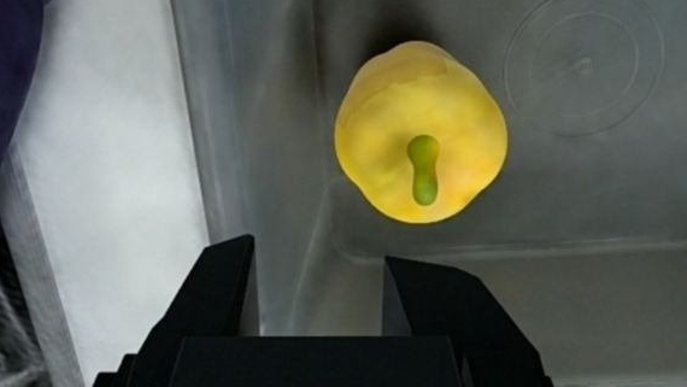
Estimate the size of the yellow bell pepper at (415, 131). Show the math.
Real size ≈ 5.1 cm
Opposite edges: (358, 71), (476, 195)
Size in the image = √((476 − 358)² + (195 − 71)²) = 171 px
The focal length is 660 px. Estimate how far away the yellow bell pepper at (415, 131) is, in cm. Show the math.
Distance from the camera = focal length × real size ÷ size in the image = 660 × 5.1 ÷ 171 = 19.7 cm
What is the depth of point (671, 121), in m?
0.24
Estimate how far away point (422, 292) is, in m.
0.12
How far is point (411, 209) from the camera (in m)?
0.20
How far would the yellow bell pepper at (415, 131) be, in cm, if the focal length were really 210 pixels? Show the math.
Distance from the camera = focal length × real size ÷ size in the image = 210 × 5.1 ÷ 171 = 6.3 cm
